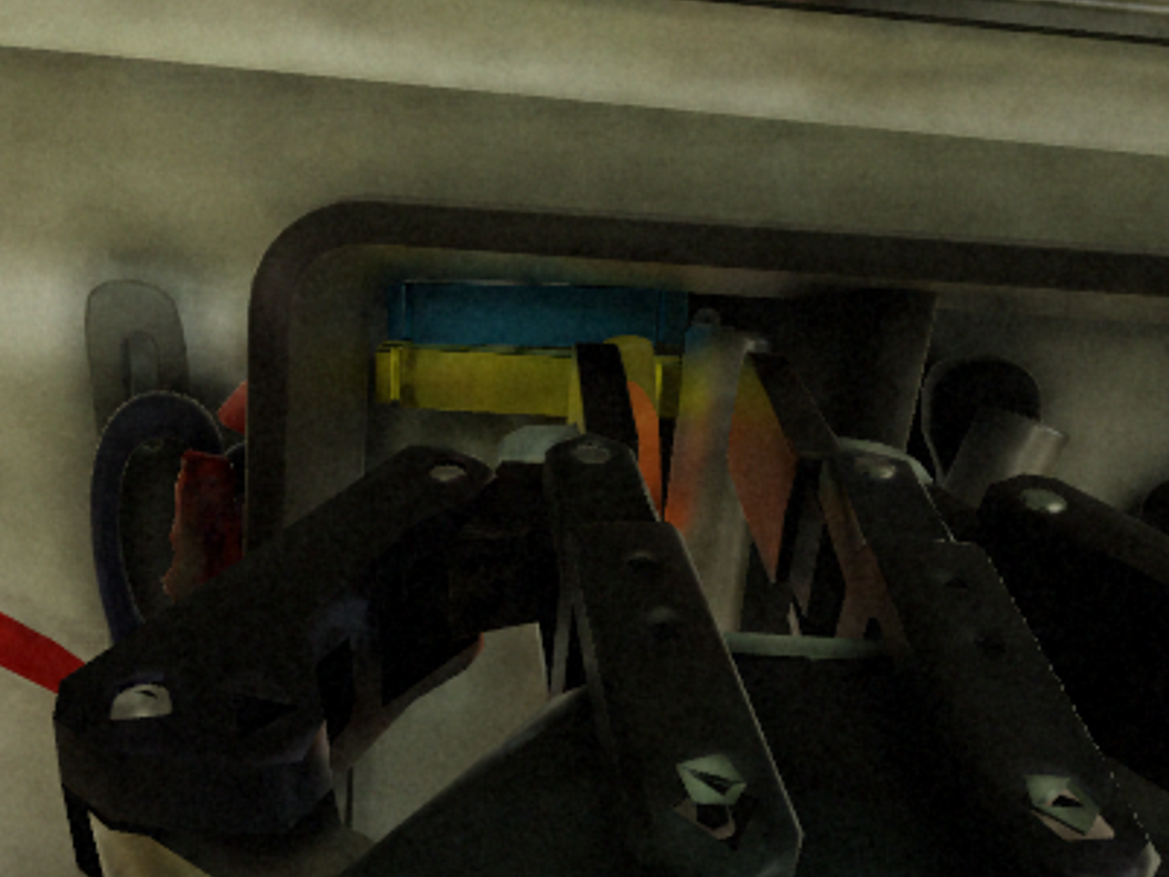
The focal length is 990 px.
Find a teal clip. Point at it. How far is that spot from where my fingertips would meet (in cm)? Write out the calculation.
Where the fingertips would meet: at (671, 400), depth ≈ 17.0 cm
Teal clip: at (424, 304), depth ≈ 20.2 cm
Forward = object depth − fingertip depth = 20.2 − 17.0 = 3.2 cm
Right of the fingertips ≈ -4.4 cm
Down from the fingertips ≈ -2.0 cm
Straight-line distance = √(forward² + right² + down²) = √(3.2² + (-4.4)² + (-2.0)²) = 5.8 cm
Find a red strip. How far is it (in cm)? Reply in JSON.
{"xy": [16, 639], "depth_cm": 24.4}
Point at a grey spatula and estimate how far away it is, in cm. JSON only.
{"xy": [103, 327], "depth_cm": 21.0}
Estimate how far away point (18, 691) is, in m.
0.250
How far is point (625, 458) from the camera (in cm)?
12.3
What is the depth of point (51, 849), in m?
0.263
